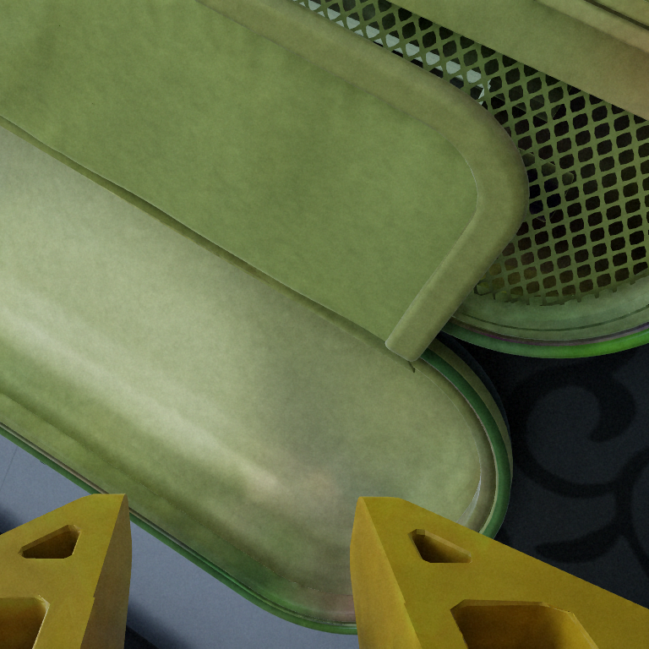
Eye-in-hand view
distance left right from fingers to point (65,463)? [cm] left 4.7cm
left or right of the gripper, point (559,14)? right
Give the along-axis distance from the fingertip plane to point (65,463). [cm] approximately 10.3cm
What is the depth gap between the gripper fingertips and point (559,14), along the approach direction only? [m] approximately 0.076m
